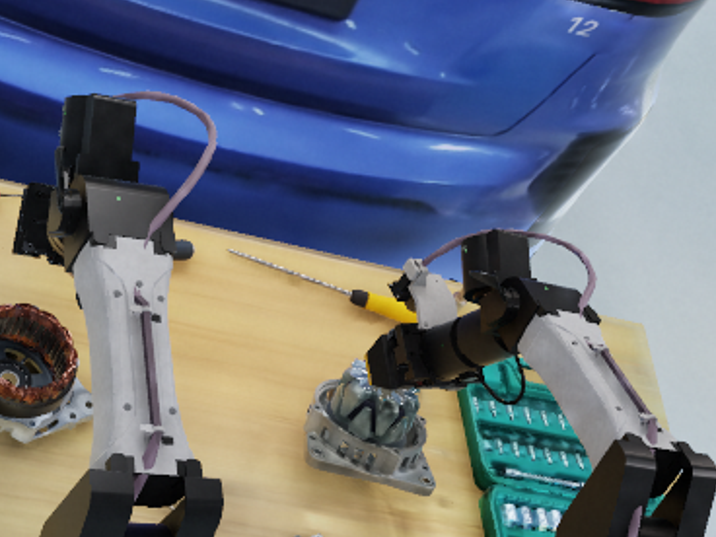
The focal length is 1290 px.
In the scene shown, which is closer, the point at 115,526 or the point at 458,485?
the point at 115,526

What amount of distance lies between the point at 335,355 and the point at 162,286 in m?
0.737

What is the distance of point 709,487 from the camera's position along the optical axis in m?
1.131

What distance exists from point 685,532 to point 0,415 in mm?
648

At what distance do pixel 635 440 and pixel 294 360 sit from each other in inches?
21.88

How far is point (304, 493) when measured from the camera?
4.856ft

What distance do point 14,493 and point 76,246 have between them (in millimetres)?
483

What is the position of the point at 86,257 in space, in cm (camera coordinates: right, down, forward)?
(-19.2, -0.6, 90.3)

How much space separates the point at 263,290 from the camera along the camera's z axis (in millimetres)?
1636

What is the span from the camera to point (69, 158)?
39.03 inches

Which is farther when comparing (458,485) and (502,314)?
(458,485)

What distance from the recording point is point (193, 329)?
60.82 inches

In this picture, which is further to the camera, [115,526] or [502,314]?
[502,314]

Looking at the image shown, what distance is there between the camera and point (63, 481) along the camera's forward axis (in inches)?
52.73

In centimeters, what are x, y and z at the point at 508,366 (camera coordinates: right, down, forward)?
(18.5, 12.3, 171.9)

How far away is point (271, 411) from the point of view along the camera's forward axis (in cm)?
152.7

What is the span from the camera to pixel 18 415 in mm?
1303
